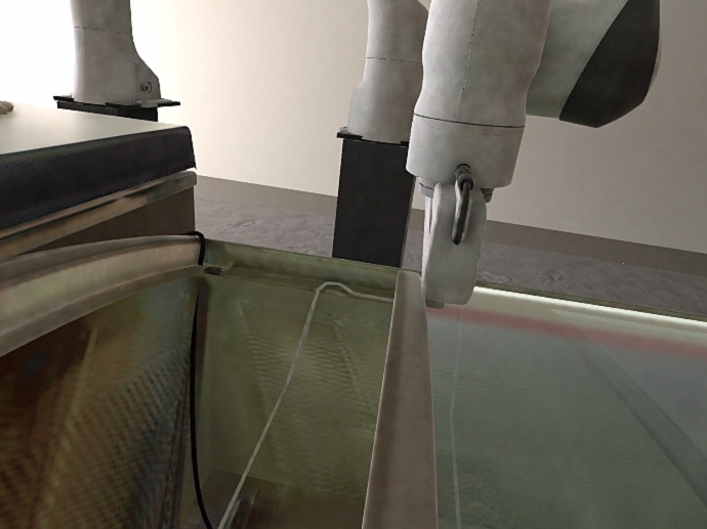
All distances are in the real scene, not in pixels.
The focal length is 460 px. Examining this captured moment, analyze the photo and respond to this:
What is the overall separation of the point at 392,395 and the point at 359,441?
535mm

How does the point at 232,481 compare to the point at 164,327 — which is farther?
the point at 232,481

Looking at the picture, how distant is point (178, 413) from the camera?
25.12 inches

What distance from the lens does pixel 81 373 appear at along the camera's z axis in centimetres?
41.5

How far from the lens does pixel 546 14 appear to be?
1.042 ft

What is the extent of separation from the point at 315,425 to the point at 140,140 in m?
0.514

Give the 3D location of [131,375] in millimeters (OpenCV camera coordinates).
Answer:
(-245, 122, 500)

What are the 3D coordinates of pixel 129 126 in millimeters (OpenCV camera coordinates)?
(-349, -215, 705)

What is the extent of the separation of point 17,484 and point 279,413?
1.370ft

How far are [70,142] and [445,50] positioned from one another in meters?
0.463

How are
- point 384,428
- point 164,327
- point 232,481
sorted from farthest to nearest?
point 232,481 → point 164,327 → point 384,428

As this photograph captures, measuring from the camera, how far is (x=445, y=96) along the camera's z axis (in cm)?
33.5

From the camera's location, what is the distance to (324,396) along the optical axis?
717mm

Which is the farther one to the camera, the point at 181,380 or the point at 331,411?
the point at 331,411

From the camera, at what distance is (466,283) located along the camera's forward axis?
31.8 centimetres

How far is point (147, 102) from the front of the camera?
96.9 cm

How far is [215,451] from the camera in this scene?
79.6 centimetres

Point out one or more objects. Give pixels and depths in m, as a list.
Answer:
- black cord (193, 448): 0.657 m
